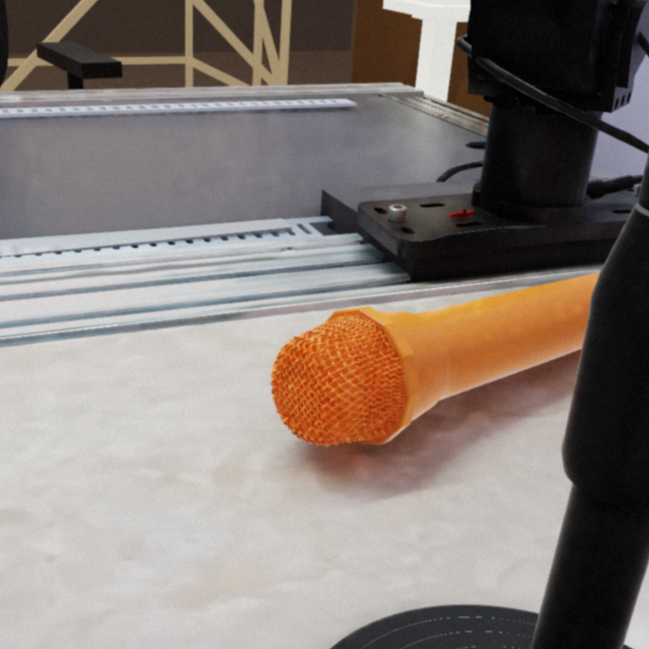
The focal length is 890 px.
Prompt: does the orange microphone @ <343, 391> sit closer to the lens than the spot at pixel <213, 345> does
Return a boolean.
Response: true

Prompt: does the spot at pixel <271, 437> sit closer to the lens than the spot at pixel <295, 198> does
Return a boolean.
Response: true

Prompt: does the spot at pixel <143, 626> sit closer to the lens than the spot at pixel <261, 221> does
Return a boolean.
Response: true

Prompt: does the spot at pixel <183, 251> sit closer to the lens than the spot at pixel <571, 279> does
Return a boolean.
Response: false

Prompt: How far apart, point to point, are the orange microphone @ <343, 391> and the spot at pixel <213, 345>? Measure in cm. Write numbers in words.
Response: twelve centimetres

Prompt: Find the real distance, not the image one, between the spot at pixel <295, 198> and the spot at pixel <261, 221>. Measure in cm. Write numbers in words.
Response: eight centimetres

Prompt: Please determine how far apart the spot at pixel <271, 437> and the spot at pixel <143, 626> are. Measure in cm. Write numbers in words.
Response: eleven centimetres

